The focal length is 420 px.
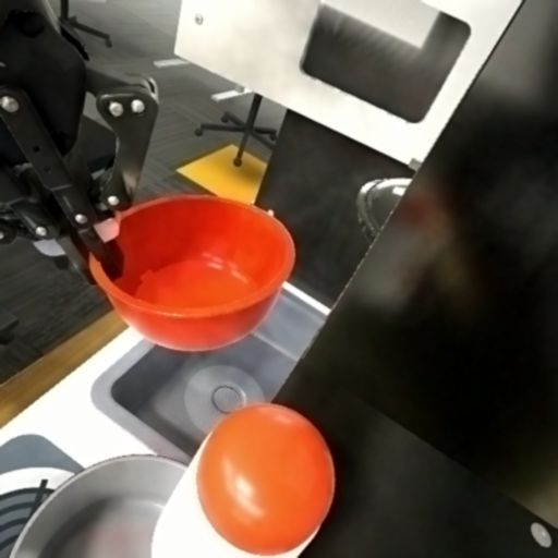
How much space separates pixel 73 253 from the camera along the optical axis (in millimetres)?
219

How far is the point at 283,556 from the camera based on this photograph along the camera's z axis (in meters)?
0.080

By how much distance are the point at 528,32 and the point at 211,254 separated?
237mm

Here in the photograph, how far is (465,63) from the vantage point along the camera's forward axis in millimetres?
336

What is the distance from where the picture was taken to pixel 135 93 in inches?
6.78

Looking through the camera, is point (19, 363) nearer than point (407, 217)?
No

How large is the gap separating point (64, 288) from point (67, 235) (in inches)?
55.98

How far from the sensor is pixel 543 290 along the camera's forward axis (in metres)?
0.120

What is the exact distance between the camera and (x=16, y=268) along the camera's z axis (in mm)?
1471

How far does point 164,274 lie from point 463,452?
0.211 meters

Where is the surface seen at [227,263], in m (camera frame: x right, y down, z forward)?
(-0.037, -0.011, 0.303)

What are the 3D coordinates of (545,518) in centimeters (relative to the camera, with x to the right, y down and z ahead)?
(10.1, 9.0, 15.9)

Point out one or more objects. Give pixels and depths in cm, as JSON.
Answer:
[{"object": "red bowl", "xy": [209, 299], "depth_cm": 28.7}, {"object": "white container", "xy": [273, 502], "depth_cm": 7.4}]

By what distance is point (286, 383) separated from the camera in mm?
166

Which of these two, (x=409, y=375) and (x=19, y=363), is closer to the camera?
(x=409, y=375)

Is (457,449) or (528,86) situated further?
(457,449)

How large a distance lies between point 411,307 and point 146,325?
0.136 metres

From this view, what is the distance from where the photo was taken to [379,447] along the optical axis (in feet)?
0.523
